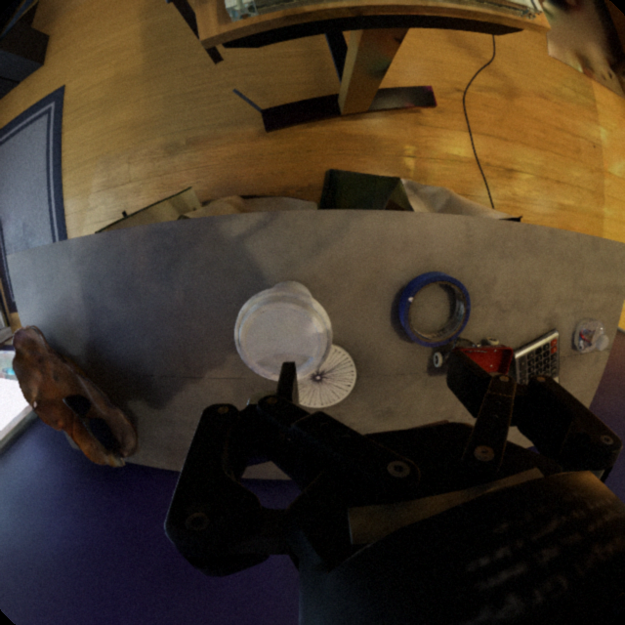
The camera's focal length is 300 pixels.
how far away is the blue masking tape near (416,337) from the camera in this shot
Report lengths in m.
0.357

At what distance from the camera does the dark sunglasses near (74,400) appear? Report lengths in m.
0.388

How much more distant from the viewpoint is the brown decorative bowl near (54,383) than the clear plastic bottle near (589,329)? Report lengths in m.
0.059

